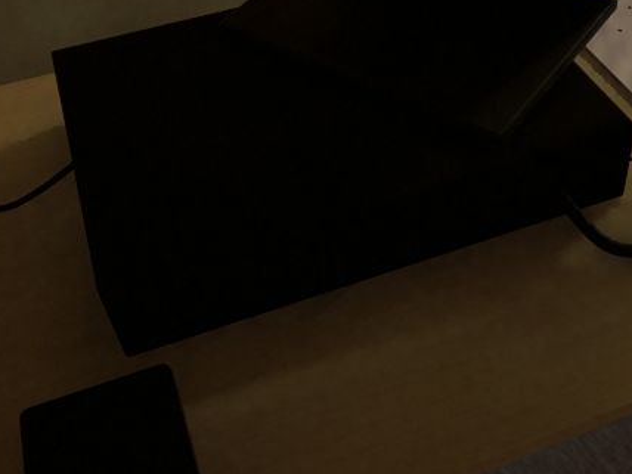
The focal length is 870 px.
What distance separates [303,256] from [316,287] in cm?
4.3

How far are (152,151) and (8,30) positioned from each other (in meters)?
1.05

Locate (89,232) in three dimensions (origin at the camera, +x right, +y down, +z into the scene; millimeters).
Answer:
(-183, -4, 729)

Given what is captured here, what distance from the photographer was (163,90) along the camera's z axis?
856 millimetres

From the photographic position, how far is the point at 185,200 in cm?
74.4

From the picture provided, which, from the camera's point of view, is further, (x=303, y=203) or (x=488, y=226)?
(x=488, y=226)

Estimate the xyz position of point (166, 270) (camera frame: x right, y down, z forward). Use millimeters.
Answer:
(-116, 26, 692)

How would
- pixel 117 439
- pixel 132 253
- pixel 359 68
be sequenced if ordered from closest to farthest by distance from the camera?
pixel 117 439 < pixel 132 253 < pixel 359 68

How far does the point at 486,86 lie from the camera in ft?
2.55

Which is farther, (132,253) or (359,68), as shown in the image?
(359,68)

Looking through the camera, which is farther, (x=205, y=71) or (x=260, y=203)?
(x=205, y=71)

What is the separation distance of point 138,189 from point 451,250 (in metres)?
0.28

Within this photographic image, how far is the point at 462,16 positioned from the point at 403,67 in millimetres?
92

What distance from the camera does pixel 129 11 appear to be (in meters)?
1.77

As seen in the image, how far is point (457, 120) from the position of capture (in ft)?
2.49

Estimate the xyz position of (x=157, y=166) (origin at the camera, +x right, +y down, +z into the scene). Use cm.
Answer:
(-13.8, -6.3, 77.8)

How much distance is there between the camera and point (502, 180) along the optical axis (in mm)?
743

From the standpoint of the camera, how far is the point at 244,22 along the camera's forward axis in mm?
898

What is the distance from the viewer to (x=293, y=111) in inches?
32.02

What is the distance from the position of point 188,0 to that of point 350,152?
116.7cm

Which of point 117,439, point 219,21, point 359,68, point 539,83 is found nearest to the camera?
point 117,439

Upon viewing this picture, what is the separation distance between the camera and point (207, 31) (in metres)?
0.92

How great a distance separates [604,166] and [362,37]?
267 millimetres
